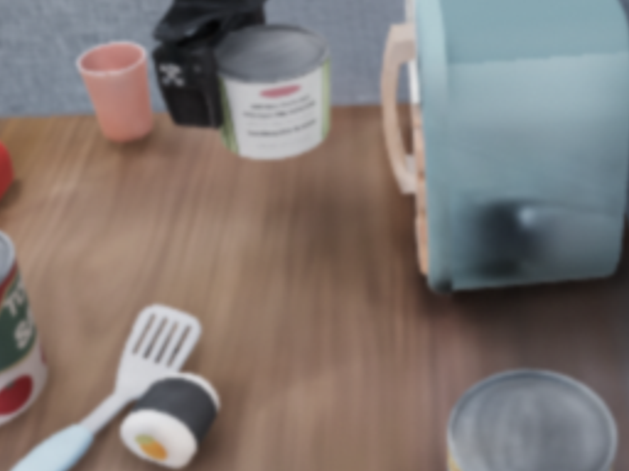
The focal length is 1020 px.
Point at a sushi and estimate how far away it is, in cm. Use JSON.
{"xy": [183, 405], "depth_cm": 42.8}
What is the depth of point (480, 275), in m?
0.494
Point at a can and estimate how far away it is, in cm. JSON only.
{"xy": [288, 121], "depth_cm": 53.6}
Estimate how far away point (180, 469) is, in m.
0.441
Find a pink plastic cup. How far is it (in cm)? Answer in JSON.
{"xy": [116, 111], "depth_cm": 64.4}
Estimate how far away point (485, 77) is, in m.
0.438
